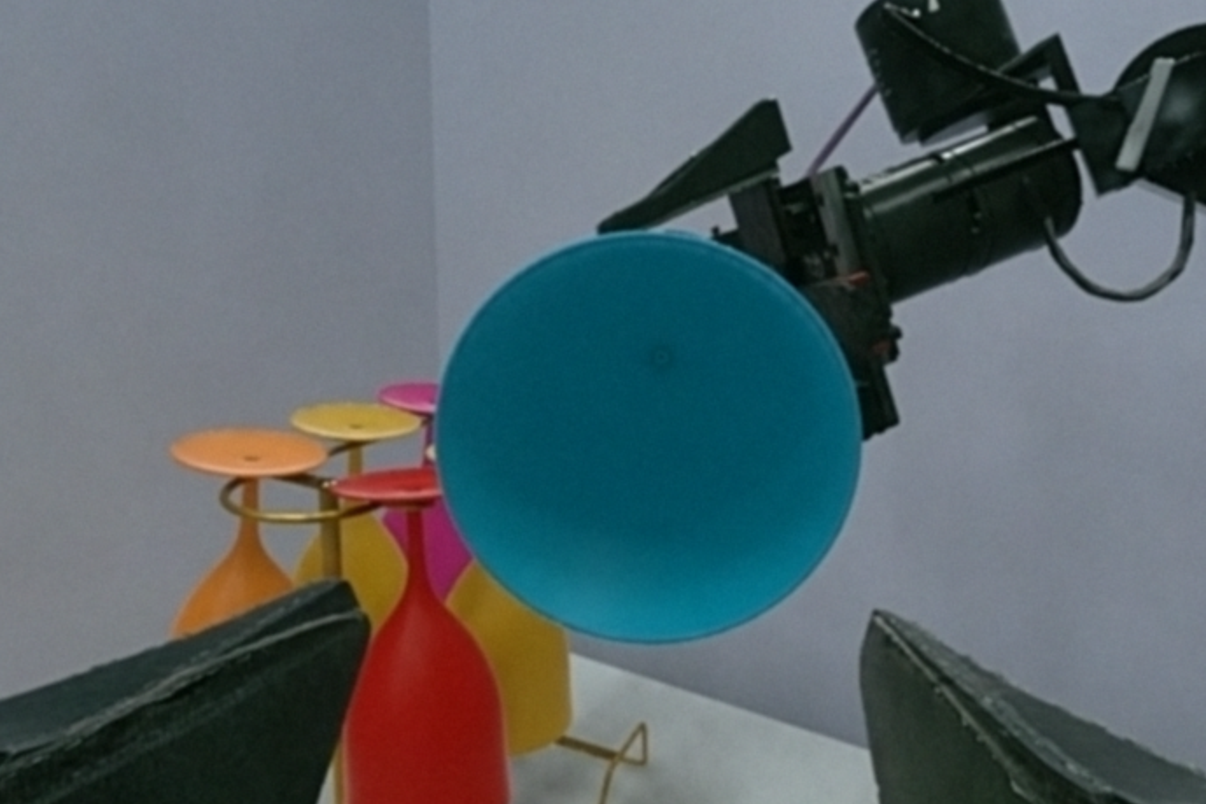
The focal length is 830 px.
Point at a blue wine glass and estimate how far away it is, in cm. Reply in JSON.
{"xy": [645, 394], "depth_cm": 25.8}
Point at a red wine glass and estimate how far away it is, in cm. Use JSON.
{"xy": [429, 785], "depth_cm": 37.5}
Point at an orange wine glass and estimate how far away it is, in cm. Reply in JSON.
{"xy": [265, 449], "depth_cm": 44.6}
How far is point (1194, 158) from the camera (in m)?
0.308
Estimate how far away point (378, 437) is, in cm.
47.0
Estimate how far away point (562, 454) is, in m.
0.230
